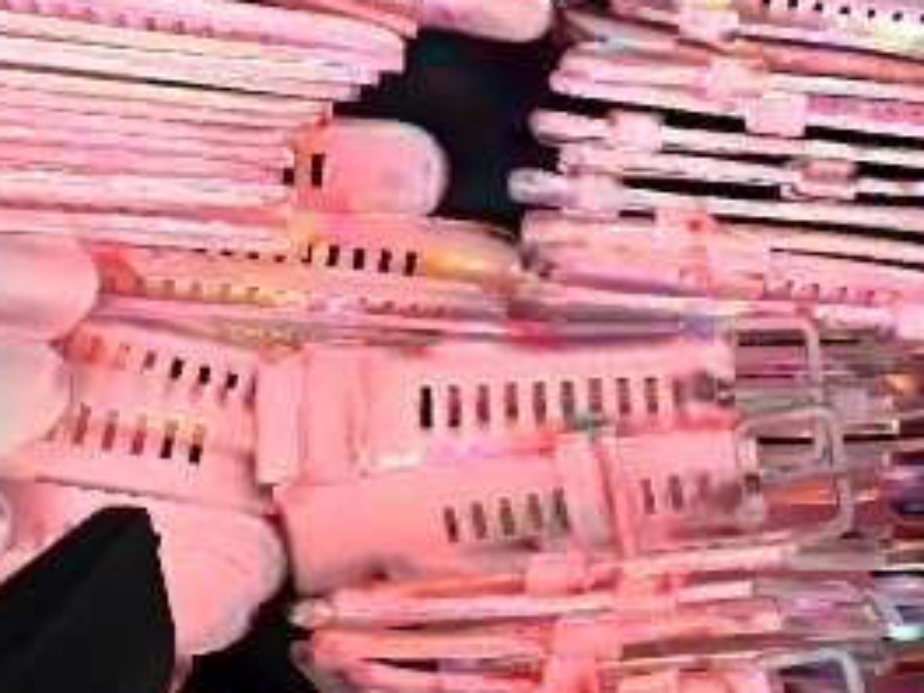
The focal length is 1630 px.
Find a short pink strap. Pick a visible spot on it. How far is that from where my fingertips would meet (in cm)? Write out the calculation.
Where the fingertips would meet: at (627, 581), depth ≈ 11.1 cm
Short pink strap: at (593, 474), depth ≈ 26.6 cm
Ahead = object depth − fingertip depth = 26.6 − 11.1 = 15.5 cm
Right of the fingertips ≈ -0.8 cm
Down from the fingertips ≈ 2.6 cm
Straight-line distance = √(ahead² + right² + down²) = √(15.5² + (-0.8)² + 2.6²) = 15.7 cm
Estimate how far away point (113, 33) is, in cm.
26.0
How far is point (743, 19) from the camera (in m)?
0.304
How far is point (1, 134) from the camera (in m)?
0.263
